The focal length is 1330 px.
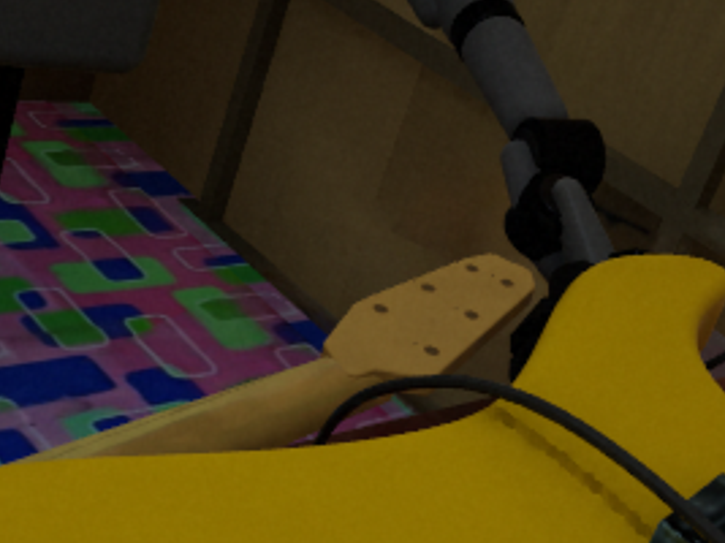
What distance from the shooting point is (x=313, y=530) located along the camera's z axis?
279 millimetres

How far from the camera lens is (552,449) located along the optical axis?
0.33 meters

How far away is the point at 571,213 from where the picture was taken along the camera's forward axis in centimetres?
97.6

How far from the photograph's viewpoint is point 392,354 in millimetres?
770

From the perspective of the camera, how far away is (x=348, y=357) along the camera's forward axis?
76.0 cm

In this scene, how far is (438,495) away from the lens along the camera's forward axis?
0.990ft

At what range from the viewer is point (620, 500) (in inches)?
12.59
